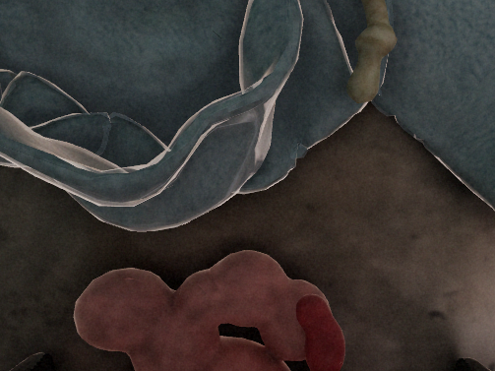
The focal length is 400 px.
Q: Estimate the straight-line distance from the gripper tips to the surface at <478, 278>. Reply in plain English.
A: The distance from the fingertips to the surface at <478, 278> is 2.3 inches.
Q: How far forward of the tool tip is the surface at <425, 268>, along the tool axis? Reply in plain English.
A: Only counting the approach direction, the surface at <425, 268> is forward of the fingertip plane by 0.5 inches.
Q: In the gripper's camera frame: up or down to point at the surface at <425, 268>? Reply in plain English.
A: To point straight at the surface at <425, 268>, the robot's hand shifts in its camera picture up.
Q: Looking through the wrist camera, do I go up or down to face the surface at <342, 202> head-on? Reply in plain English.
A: Pointing the TCP at the surface at <342, 202> means moving it in the image up.
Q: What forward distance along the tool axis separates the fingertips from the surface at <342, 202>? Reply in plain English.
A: The gripper's remaining advance to be level with the surface at <342, 202> is 0.6 inches.
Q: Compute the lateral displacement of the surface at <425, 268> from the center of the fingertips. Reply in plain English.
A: Compared with the fingertips, the surface at <425, 268> sits off to the side by 1.6 inches to the right.
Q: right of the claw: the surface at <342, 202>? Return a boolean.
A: True
